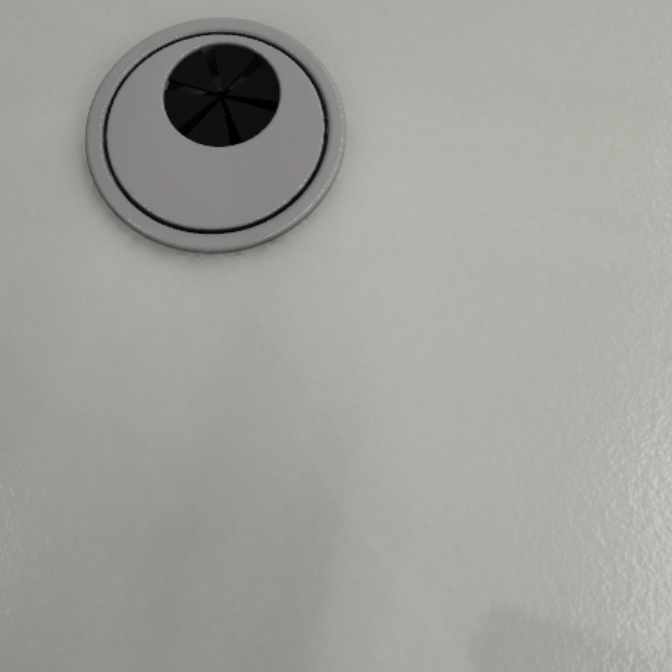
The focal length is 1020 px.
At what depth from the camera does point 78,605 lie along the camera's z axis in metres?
0.207

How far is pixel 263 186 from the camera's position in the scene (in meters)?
0.230

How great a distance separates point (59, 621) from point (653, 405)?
0.427 ft

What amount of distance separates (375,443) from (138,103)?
9.6cm

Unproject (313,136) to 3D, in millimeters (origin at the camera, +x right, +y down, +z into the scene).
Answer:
(-5, -46, 233)

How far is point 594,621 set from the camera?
0.666ft

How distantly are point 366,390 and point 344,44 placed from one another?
0.085 m

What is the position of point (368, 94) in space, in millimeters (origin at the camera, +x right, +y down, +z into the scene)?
(8, -57, 239)

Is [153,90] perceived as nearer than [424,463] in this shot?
No

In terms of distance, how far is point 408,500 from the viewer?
0.211 metres

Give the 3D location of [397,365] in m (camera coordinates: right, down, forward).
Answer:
(0.013, 0.006, 0.220)

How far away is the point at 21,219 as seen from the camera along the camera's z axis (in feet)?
0.762

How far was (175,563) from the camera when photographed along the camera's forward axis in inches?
8.23

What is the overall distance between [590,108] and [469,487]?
94 mm

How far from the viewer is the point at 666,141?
0.233m

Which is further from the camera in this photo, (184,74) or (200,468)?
(184,74)

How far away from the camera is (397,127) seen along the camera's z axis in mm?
236

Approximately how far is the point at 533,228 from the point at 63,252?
0.105 metres

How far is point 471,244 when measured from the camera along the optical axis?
0.227m

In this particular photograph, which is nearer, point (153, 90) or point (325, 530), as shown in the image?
point (325, 530)

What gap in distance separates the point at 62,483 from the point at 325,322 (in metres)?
0.065
